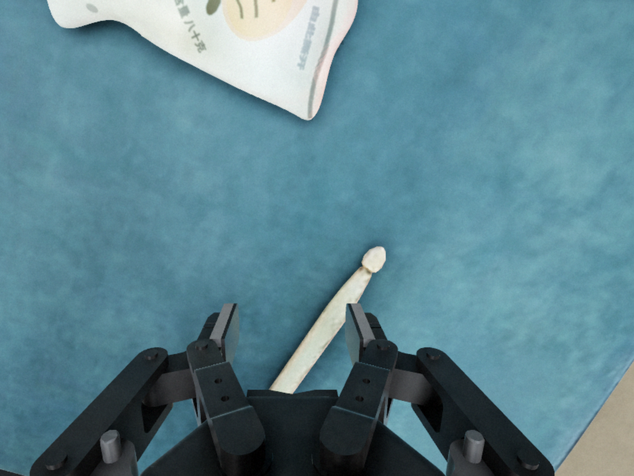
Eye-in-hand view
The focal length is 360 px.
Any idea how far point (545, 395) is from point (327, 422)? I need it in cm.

roughly 27.1cm

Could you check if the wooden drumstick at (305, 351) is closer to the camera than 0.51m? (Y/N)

Y

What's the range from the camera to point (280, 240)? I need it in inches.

roughly 9.6in

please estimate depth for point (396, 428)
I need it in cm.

roughly 29.4cm

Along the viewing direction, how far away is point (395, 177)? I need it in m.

roughly 0.237m

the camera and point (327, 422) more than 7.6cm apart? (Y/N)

Y

